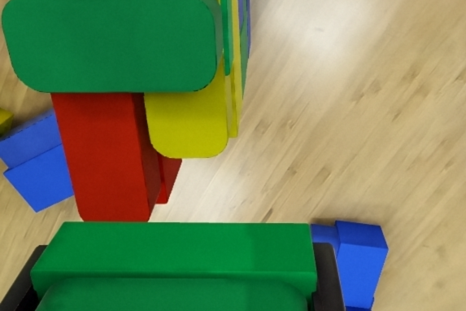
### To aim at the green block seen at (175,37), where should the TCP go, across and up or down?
Left: 0.4 cm, up: 5.7 cm.

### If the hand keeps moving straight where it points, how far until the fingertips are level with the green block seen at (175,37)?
Roughly 2.8 cm.

